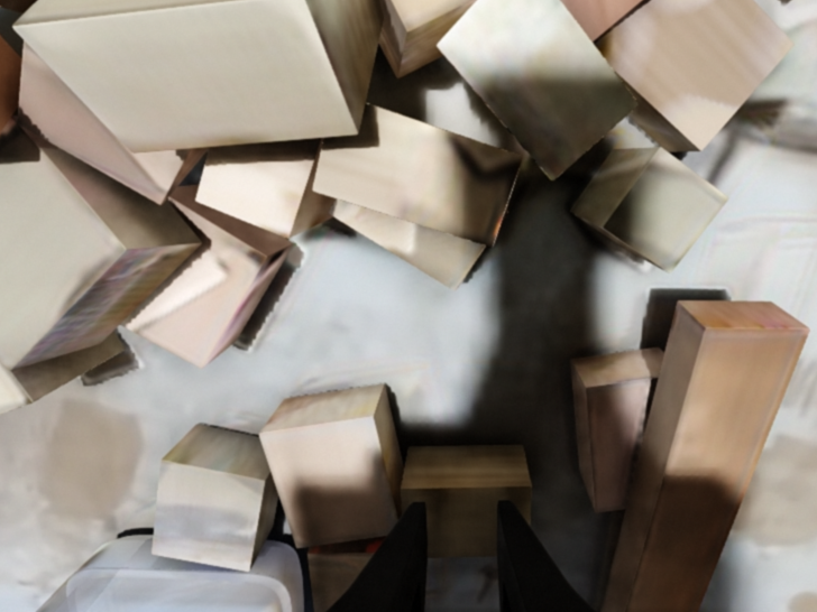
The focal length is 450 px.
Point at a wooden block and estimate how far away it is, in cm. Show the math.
Pixel: (304, 437)
Edges: (322, 392), (345, 541)
Size in the image = √((345 - 322)² + (541 - 392)²) = 151 px
Physical size ≈ 3.5 cm
Distance = focal length × physical size / size in the image = 450 × 3.5 / 151 = 10.4 cm
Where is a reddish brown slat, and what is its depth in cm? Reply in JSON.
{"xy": [745, 367], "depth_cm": 7.8}
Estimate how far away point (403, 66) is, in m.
0.082
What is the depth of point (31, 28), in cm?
4.5
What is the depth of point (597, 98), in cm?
6.3
